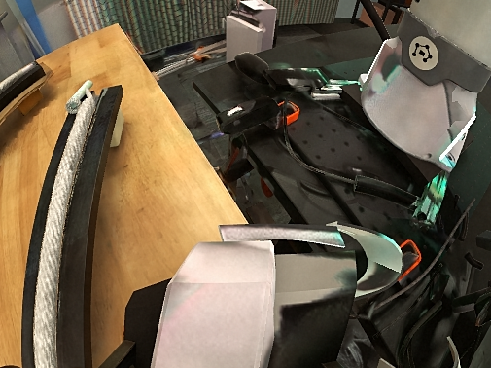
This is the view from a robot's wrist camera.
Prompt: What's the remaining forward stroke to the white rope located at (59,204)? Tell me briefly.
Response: 83 millimetres.

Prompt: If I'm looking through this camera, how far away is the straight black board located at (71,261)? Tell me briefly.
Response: Looks like 180 millimetres.

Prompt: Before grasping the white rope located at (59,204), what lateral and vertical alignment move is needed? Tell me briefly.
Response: About 143 millimetres left and 78 millimetres up.

